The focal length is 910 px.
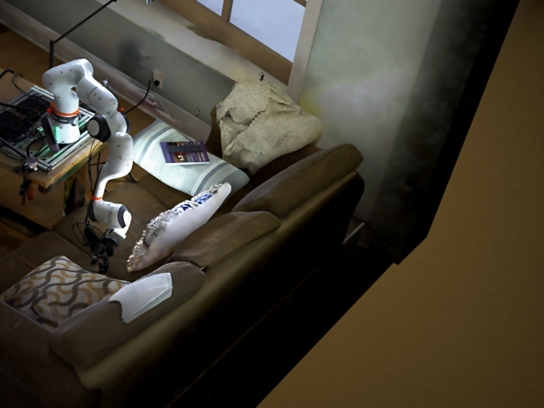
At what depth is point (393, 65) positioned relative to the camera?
15.295ft

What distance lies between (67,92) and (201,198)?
30.67 inches

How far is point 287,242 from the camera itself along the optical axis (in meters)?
4.280

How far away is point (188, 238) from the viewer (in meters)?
4.007

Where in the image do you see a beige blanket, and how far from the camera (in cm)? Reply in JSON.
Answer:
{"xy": [261, 122], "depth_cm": 475.0}

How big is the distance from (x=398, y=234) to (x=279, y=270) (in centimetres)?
103.1

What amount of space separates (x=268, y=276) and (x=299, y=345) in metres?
0.536

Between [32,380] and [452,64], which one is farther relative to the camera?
[452,64]

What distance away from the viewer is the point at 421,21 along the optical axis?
4447 mm

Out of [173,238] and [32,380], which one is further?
[173,238]

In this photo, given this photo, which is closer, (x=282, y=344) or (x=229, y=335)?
(x=229, y=335)

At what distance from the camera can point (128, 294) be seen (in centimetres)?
349.3

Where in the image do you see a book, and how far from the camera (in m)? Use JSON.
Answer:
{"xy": [184, 158], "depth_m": 4.593}

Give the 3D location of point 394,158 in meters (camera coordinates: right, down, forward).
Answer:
(0.667, -0.248, 4.921)

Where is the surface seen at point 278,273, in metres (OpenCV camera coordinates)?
(0.031, 0.339, 4.396)

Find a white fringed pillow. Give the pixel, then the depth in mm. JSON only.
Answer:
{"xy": [169, 235], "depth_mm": 3942}

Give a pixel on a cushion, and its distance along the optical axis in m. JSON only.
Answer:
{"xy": [199, 248], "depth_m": 3.885}

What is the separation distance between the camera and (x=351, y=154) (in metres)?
4.493

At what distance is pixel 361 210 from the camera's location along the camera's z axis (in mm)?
5234

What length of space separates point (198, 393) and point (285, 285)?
2.340 feet

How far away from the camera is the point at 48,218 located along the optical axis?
197.74 inches

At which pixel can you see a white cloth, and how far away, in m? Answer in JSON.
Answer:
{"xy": [145, 296], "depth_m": 3.500}
